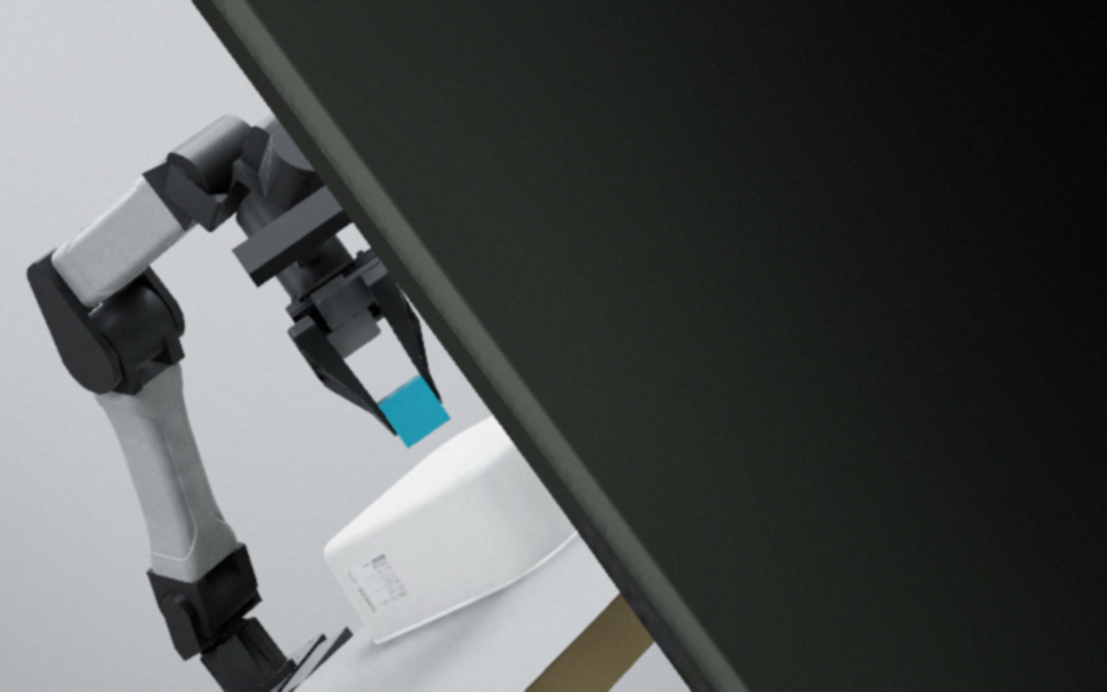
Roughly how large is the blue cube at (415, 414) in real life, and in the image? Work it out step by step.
Real size: about 4.4 cm
Edge pixels: (397, 388), (429, 433)
Size in the image = sqrt((429 - 397)^2 + (433 - 388)^2) = 55 px
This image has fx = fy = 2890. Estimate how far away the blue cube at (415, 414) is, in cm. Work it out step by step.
Depth = focal length * real size / size in the image = 2890 * 4.4 / 55 = 231.2 cm
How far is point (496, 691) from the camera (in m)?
1.884
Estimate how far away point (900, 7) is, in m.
1.145
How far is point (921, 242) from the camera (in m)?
1.088
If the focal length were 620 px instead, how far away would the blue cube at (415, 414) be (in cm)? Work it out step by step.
Depth = focal length * real size / size in the image = 620 * 4.4 / 55 = 49.6 cm
